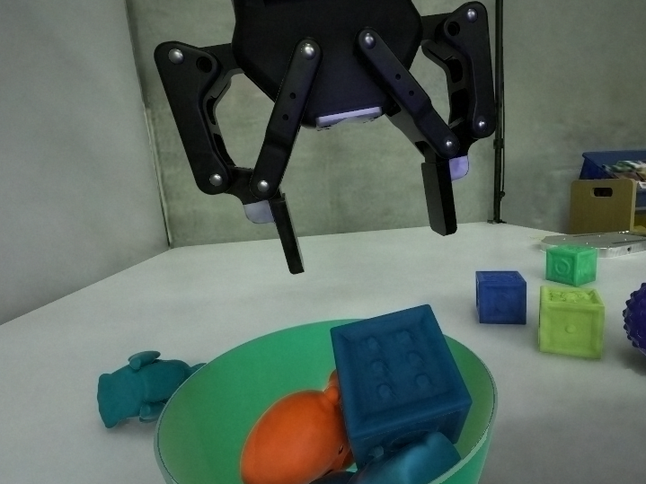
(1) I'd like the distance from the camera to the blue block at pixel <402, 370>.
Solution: 0.16m
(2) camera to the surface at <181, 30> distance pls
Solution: 1.21m
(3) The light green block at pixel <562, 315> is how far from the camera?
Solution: 0.30m
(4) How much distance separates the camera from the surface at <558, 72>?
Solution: 1.36m
